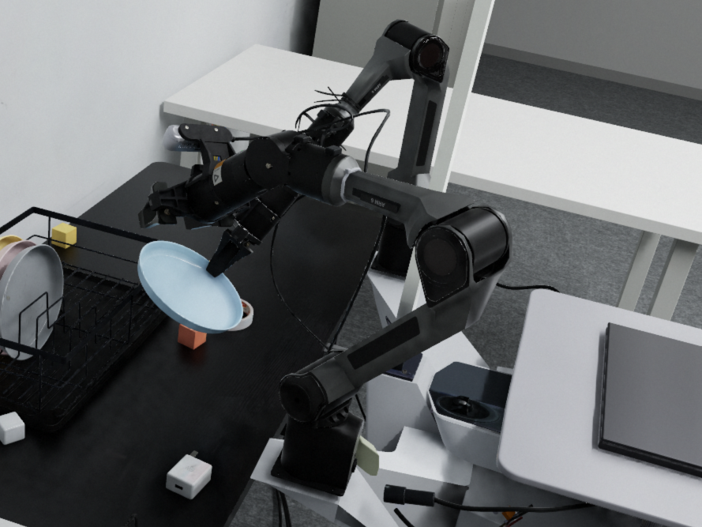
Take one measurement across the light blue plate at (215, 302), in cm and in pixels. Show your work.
Actual size: about 18.2 cm
Edges: (142, 247), (232, 327)
Size in pixels = sqrt((232 - 142)^2 + (327 - 247)^2) = 120 px
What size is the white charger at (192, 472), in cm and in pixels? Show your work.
Actual size: about 5.7 cm
Edges: (173, 492), (203, 462)
Size in pixels = sqrt((203 - 173)^2 + (492 - 462)^2) = 42 px
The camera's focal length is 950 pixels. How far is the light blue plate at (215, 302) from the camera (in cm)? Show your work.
Distance = focal length * actual size / size in pixels = 950 * 18.2 / 120 = 144.1 cm
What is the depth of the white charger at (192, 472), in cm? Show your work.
Distance = focal length * actual size / size in pixels = 950 * 5.7 / 42 = 128.9 cm
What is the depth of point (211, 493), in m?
1.298
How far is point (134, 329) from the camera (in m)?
1.610
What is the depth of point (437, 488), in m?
1.313
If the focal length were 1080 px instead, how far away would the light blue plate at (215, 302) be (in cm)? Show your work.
Distance = focal length * actual size / size in pixels = 1080 * 18.2 / 120 = 163.8 cm
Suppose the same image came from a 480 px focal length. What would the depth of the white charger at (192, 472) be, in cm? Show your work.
Distance = focal length * actual size / size in pixels = 480 * 5.7 / 42 = 65.1 cm
